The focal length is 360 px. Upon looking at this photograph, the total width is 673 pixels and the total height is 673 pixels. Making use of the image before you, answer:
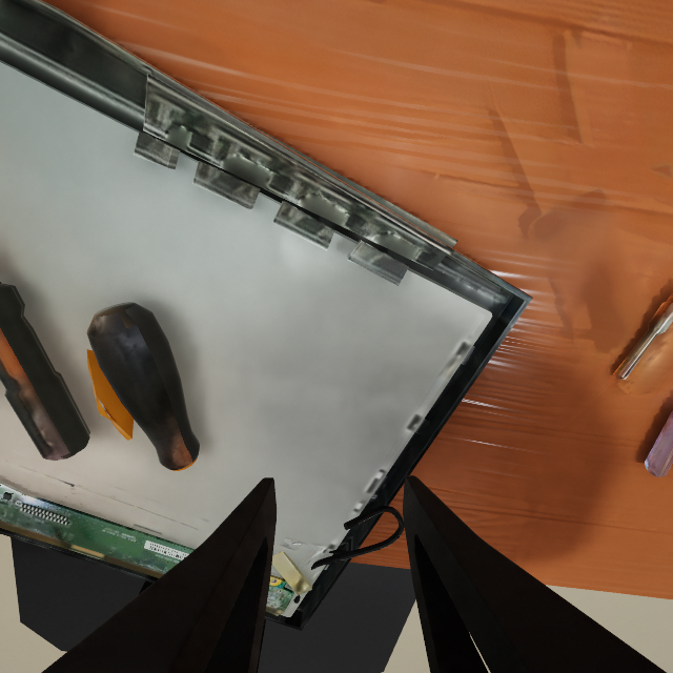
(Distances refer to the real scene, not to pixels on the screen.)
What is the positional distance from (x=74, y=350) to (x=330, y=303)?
113 millimetres

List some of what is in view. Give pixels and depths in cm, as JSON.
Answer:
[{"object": "black cable", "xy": [328, 559], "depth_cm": 19.2}, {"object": "green circuit board", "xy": [63, 525], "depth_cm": 18.6}, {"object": "tan tape", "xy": [284, 563], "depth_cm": 19.6}]

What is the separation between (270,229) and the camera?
13.6 centimetres

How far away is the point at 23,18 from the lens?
0.394 ft

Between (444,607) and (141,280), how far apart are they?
0.147 metres

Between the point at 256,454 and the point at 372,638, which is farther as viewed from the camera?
the point at 372,638

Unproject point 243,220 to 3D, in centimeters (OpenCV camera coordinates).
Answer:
(-3.5, -4.4, 13.5)

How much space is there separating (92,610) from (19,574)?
0.394 feet

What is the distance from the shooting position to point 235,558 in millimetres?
65

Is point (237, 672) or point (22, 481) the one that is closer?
point (237, 672)

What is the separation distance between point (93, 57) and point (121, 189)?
0.144ft

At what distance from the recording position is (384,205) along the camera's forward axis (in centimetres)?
13.5

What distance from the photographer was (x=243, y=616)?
80mm

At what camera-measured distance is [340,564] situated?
7.93 inches

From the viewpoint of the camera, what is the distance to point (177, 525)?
18.9 centimetres

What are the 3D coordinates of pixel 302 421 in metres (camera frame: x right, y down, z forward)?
(-0.016, 0.039, 0.166)

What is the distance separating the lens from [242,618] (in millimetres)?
80

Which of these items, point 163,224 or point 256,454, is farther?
point 256,454
